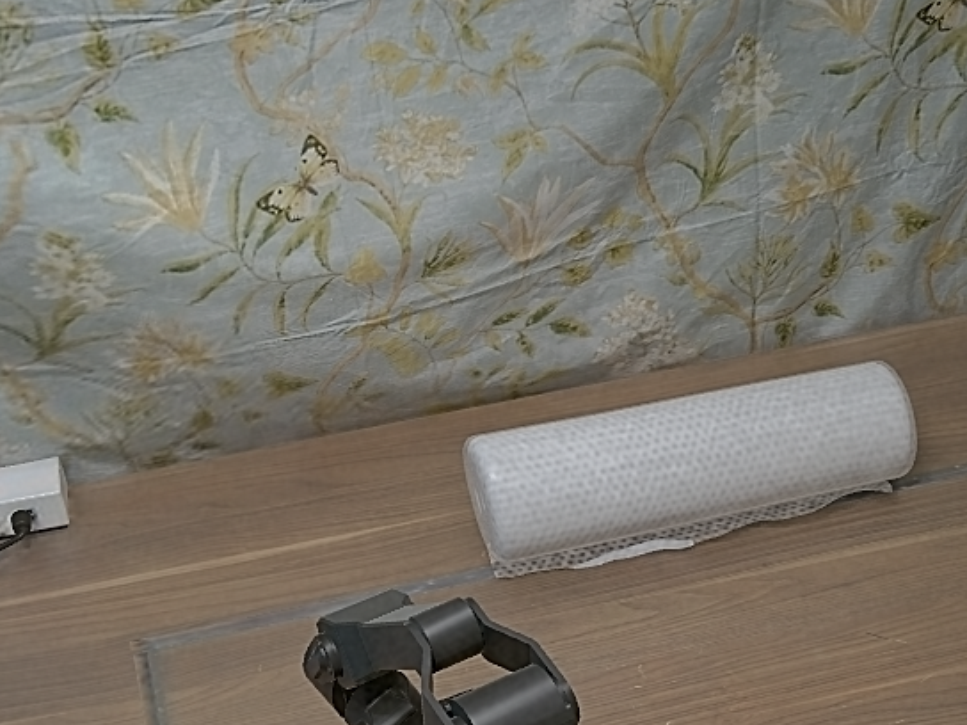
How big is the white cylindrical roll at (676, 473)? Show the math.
Physical size ≈ 43.5 cm
Endpoints: (474, 511), (916, 428)
Apparent size = sqrt((916 - 474)^2 + (511 - 428)^2) = 450 px
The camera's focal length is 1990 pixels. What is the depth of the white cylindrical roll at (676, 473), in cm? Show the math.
Distance = focal length * physical size / apparent size = 1990 * 43.5 / 450 = 192.4 cm
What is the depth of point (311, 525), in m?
2.003
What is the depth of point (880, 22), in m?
1.976
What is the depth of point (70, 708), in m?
1.830
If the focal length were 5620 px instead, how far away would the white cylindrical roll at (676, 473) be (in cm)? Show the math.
Distance = focal length * physical size / apparent size = 5620 * 43.5 / 450 = 543.3 cm
